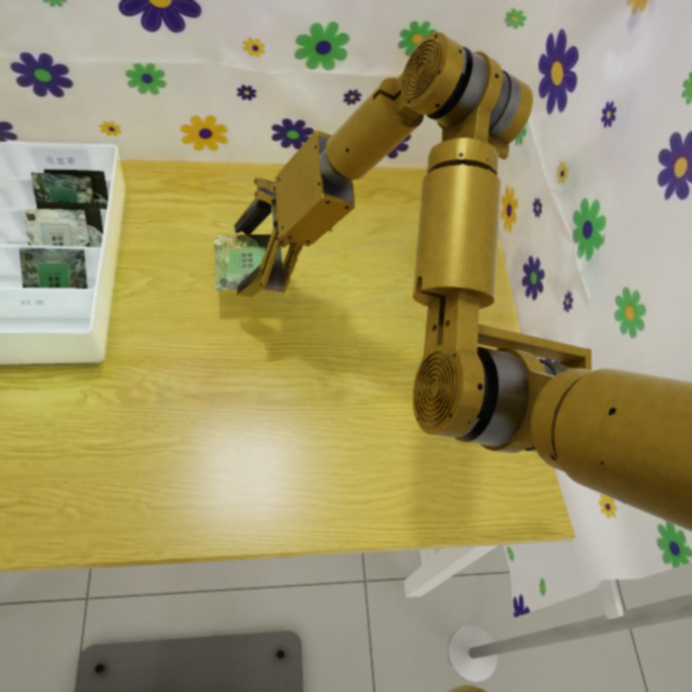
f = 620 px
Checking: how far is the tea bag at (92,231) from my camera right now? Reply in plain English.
Somewhere near 83.7 cm.
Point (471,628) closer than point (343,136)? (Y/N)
N
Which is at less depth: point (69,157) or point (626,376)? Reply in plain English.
Point (626,376) is in front.
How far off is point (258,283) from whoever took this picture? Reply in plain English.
Estimated at 76.3 cm.
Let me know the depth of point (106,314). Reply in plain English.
It's about 80.6 cm away.
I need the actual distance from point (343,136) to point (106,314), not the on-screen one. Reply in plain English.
40.8 cm or so.
